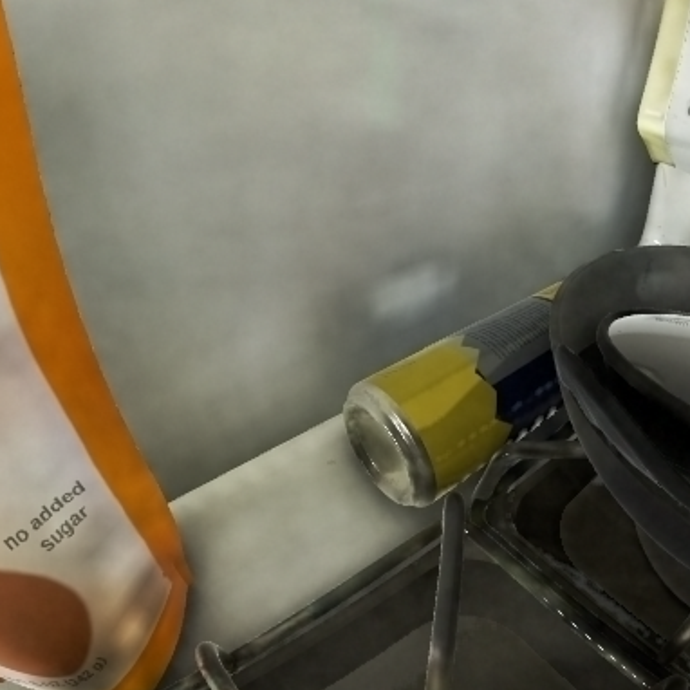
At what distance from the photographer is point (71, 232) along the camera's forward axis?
15.6cm

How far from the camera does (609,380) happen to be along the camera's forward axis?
0.437ft

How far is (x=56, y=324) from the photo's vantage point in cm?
8.8

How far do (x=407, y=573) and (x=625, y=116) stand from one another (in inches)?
14.27

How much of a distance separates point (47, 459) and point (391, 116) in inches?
7.69

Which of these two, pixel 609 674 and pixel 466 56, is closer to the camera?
pixel 609 674

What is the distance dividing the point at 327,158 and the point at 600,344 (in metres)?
0.139

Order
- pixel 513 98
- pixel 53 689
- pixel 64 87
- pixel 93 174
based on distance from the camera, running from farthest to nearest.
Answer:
pixel 513 98
pixel 93 174
pixel 64 87
pixel 53 689

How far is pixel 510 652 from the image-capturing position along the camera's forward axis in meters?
0.148

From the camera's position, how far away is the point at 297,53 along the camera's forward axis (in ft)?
0.554

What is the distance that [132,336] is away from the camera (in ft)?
0.619

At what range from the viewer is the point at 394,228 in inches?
9.37

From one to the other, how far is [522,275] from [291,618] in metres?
0.267

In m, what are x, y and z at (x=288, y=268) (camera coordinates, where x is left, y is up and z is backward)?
(0.027, 0.036, -0.216)

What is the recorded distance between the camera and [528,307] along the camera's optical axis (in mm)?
205

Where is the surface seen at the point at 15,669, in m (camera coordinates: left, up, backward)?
(0.111, -0.096, -0.098)

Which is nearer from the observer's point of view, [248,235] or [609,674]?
[609,674]
